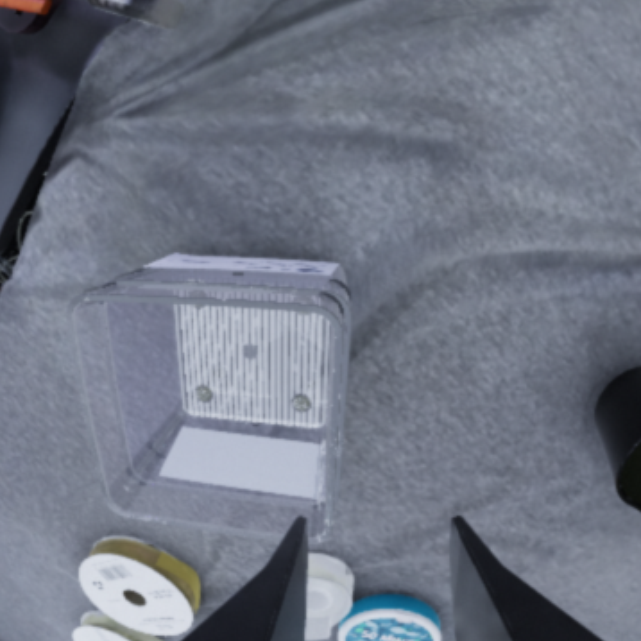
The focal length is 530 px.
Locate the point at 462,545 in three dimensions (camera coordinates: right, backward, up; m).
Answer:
(0.035, -0.118, -0.054)

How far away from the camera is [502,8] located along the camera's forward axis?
205 mm

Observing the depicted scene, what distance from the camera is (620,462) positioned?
0.206m

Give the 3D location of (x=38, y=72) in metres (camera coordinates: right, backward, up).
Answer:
(-0.150, -0.239, 0.138)

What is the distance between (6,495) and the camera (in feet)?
1.185

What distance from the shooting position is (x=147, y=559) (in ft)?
1.122

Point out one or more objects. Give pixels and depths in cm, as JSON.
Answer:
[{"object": "black tape dispenser", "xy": [636, 418], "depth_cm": 21.2}, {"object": "white ribbon spool", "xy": [115, 579], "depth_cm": 34.9}, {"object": "clear container", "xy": [153, 393], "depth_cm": 23.9}]

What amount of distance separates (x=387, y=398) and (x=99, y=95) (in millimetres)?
223

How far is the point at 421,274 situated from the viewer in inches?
10.00

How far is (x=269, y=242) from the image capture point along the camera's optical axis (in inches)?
10.32

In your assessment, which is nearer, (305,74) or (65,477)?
(305,74)

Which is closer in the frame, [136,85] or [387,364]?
[136,85]

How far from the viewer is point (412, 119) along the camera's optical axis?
0.727 ft

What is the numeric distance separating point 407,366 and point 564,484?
0.128 meters

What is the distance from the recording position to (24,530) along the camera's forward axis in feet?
1.253

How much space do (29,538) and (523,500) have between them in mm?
398

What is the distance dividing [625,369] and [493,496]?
11.1cm

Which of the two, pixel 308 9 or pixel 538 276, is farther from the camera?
pixel 538 276
